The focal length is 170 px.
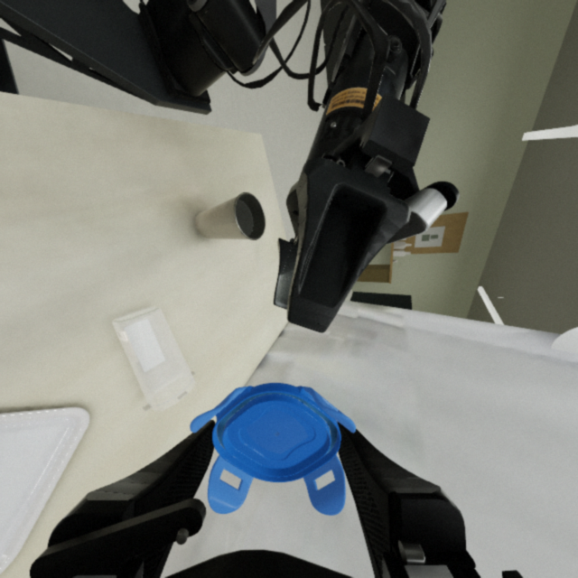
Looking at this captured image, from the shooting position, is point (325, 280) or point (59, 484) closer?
point (325, 280)

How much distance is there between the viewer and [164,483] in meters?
0.076

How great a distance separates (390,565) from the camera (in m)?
0.057

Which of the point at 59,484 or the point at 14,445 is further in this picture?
the point at 59,484

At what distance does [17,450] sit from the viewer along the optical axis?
222mm

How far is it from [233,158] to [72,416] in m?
0.614

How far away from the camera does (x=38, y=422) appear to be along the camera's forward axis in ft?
0.766

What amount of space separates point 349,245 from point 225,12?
0.364 m

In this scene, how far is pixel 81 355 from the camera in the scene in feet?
0.871

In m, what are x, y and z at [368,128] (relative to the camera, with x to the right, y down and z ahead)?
(0.030, -0.060, 0.066)

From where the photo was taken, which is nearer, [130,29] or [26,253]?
[26,253]

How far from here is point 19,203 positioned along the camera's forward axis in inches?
8.44

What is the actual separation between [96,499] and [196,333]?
15.47 inches

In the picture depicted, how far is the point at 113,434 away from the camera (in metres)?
0.302

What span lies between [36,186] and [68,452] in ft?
1.208

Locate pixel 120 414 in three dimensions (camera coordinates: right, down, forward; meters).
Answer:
(-0.298, 0.221, 0.309)

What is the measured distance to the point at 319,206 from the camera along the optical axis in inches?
3.04
